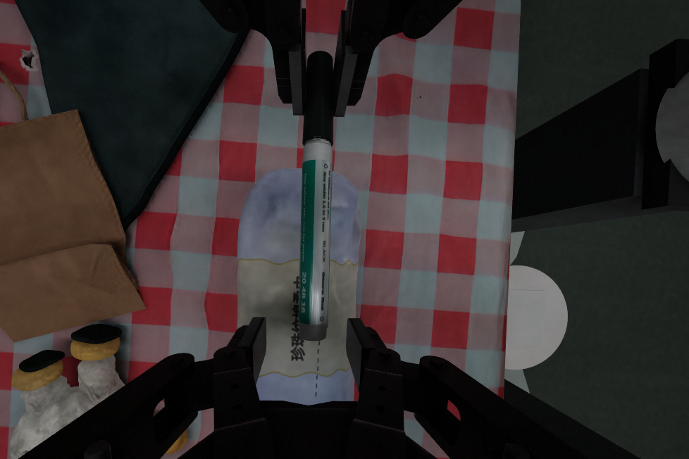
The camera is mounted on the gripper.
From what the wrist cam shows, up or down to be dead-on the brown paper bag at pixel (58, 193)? Up
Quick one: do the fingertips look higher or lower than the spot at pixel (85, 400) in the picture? Higher
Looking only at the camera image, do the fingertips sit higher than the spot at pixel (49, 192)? No
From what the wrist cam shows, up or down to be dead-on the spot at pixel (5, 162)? Up
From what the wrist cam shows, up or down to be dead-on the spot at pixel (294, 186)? Up
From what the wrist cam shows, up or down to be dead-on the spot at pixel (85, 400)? Down
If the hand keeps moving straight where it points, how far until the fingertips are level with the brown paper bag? 14.6cm
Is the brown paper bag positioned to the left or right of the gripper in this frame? Left
